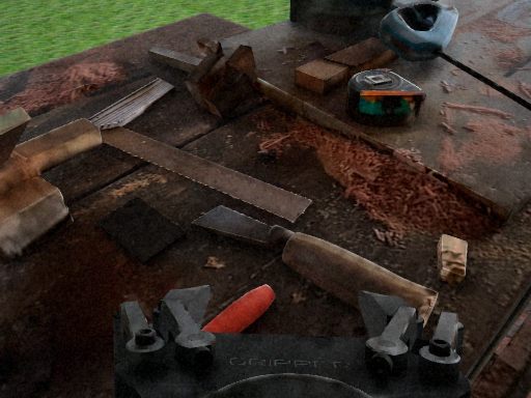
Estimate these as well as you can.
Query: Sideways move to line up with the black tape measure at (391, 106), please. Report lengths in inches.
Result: right: 5.0in
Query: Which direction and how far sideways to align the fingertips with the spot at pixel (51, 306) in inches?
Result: left: 7.7in
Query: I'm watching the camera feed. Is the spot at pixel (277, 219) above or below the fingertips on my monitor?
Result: above
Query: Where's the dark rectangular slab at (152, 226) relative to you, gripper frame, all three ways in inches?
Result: left: 5.0in / up: 0.1in / forward: 7.9in
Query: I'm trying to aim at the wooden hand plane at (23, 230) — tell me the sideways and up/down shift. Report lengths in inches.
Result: left: 9.4in / up: 0.1in
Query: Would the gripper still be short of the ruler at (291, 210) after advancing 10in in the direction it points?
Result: no
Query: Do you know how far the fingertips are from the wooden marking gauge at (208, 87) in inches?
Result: 15.7in
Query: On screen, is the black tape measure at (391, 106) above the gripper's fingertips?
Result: yes
